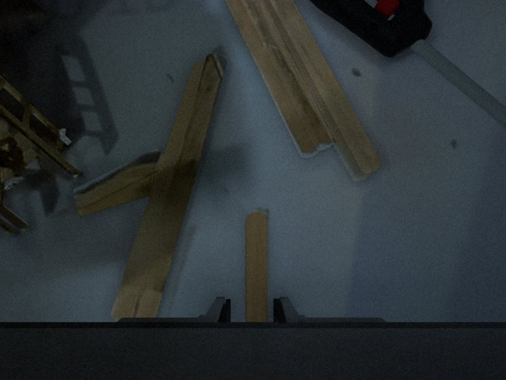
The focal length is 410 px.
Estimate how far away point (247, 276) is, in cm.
20.0
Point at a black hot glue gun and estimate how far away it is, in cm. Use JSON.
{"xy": [393, 29], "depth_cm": 20.1}
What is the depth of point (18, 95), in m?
0.176
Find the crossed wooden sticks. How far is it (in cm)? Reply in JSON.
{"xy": [137, 191], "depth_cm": 20.7}
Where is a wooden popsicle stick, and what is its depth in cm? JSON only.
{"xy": [256, 265], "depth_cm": 20.1}
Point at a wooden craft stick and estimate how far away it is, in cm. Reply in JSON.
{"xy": [95, 193], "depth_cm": 20.5}
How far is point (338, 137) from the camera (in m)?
0.211
